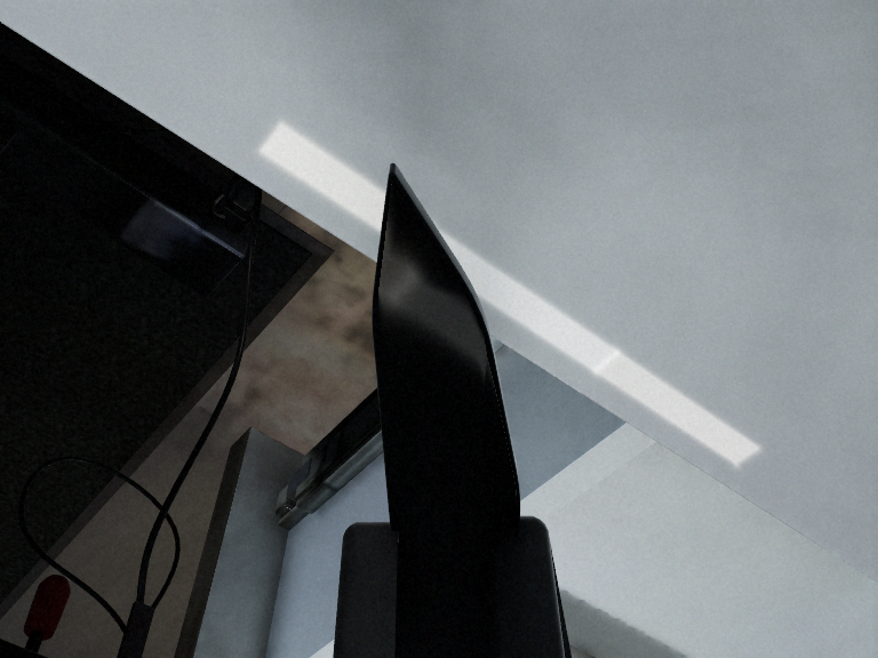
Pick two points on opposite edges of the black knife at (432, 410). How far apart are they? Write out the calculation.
Physical size: about 1.3 cm
Opposite edges: (379, 415), (505, 404)
Size in the image = sqrt((505 - 379)^2 + (415 - 404)^2) = 126 px
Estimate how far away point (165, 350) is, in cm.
130.3
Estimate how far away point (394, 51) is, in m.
0.129
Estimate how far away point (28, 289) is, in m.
1.238
